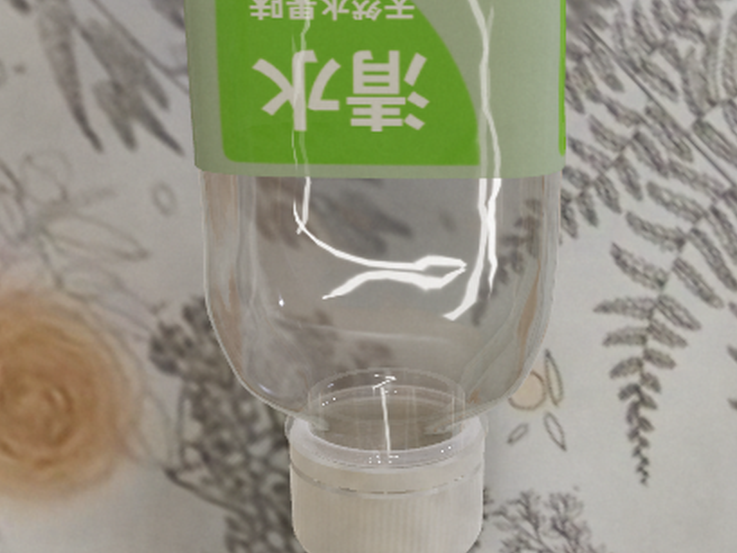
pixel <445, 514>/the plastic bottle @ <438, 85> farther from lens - pixel <445, 514>
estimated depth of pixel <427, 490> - 0.169 m
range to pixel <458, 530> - 0.173 m
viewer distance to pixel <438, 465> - 0.168 m
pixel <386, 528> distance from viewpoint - 0.169 m
